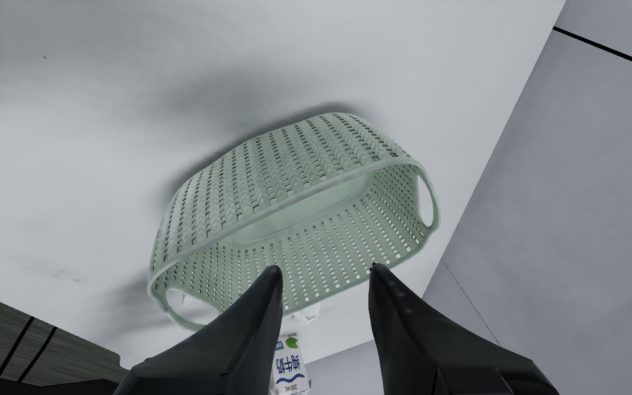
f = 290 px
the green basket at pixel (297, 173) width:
19.8 cm
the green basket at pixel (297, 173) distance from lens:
18.2 cm
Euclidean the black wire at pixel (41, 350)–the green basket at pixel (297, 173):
62.5 cm
